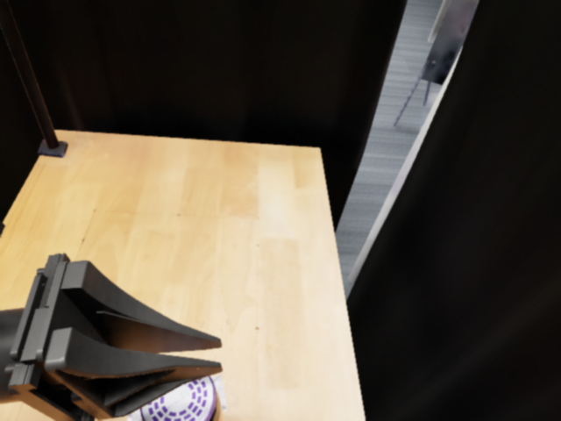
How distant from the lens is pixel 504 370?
2.000 ft

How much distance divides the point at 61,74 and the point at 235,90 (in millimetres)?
356

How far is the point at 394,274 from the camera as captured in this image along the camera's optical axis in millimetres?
1143

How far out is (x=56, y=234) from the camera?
690 millimetres

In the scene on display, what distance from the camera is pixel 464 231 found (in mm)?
809

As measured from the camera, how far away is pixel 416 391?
928mm

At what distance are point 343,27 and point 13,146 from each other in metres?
0.80

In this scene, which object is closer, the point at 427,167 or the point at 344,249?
the point at 427,167

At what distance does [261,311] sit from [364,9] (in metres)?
0.61

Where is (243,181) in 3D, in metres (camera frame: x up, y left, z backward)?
(0.061, 0.078, -0.831)

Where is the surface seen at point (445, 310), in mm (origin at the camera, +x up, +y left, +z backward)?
(-214, -353, -851)

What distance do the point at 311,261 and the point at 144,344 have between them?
45.2 cm

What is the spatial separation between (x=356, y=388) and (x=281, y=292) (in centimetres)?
18.5

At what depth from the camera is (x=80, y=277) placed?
0.23 m

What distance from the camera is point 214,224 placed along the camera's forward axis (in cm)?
74.4

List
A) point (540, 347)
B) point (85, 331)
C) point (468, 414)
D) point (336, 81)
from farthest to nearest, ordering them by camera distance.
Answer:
1. point (336, 81)
2. point (468, 414)
3. point (540, 347)
4. point (85, 331)

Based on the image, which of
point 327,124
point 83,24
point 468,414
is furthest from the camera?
point 327,124

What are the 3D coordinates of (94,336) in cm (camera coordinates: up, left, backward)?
(-8.4, 12.5, -26.7)

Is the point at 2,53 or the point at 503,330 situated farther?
the point at 2,53

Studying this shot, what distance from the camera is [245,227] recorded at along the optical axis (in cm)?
74.9

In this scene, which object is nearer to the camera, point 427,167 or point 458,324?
point 458,324

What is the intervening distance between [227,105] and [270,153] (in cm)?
14.6

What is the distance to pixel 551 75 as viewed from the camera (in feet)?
1.86
